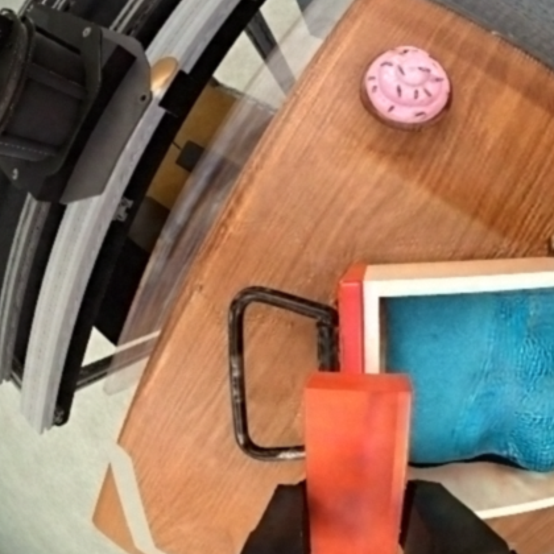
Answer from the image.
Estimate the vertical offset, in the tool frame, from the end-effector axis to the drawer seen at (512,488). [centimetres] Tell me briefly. Move 3.5 cm down.
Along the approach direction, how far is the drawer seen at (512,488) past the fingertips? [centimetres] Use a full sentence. The gripper's remaining advance to be level with the drawer seen at (512,488) is 3.9 cm.
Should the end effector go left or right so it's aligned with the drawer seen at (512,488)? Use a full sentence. Relative to the gripper, the drawer seen at (512,488) is on the right.
